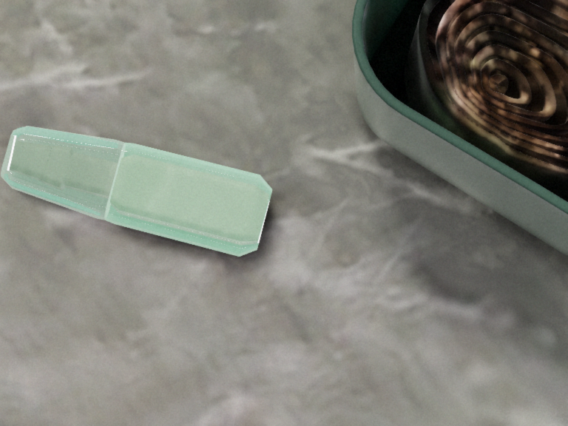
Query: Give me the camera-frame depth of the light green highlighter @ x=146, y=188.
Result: about 58.4cm
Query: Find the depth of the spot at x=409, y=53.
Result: about 58.1cm
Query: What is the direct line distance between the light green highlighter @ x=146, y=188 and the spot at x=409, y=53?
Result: about 9.3cm
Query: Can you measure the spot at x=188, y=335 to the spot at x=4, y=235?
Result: about 6.7cm
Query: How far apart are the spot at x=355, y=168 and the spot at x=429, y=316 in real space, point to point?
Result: about 5.4cm
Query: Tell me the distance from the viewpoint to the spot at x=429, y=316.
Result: about 59.6cm
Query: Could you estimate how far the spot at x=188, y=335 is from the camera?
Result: about 59.2cm
